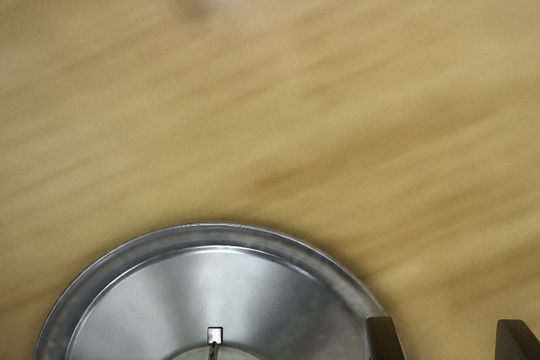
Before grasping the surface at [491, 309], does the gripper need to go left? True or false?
false

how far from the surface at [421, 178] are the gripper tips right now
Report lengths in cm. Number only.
5.3

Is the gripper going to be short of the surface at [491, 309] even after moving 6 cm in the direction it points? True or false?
false

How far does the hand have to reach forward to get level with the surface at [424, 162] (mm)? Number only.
35

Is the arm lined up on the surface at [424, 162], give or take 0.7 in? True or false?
false

